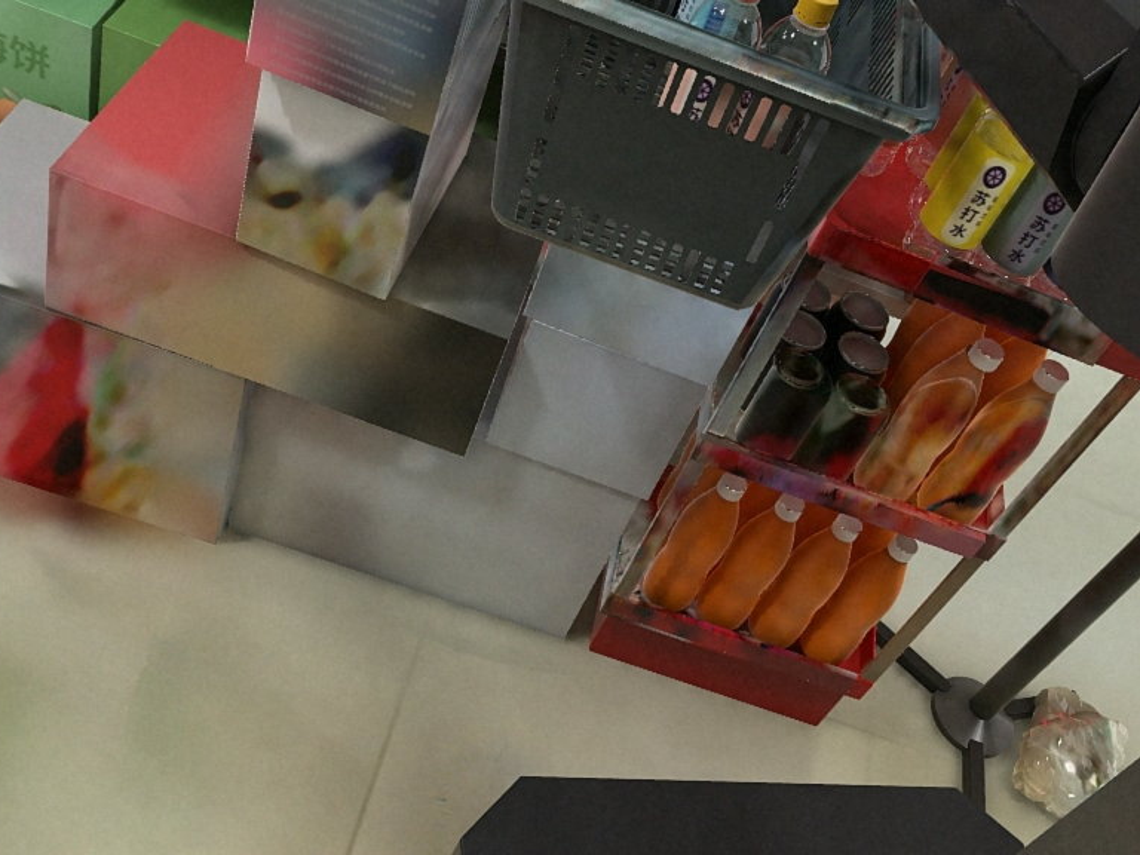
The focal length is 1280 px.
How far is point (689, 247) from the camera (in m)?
0.999
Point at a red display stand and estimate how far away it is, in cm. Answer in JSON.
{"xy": [754, 683], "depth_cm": 160.7}
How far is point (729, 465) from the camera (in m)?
1.309
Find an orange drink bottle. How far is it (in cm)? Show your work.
Position in the image: (912, 438)
Edge pixels: (904, 398), (957, 435)
Size in pixels = sqrt((957 - 904)^2 + (435 - 398)^2) = 65 px
Physical size ≈ 6.4 cm
Distance = focal length * physical size / size in pixels = 1280 * 6.4 / 65 = 126.0 cm
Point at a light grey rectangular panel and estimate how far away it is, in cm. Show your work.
Position in the image: (649, 408)
Edge pixels: (506, 379), (678, 443)
Size in pixels = sqrt((678 - 506)^2 + (443 - 379)^2) = 184 px
Physical size ≈ 19.1 cm
Distance = focal length * physical size / size in pixels = 1280 * 19.1 / 184 = 132.9 cm
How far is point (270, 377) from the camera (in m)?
1.327
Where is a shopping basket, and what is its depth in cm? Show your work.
Position in the image: (665, 174)
Edge pixels: (496, 155), (873, 155)
Size in pixels = 873 - 496 = 377 px
Physical size ≈ 28.3 cm
Distance = focal length * physical size / size in pixels = 1280 * 28.3 / 377 = 96.1 cm
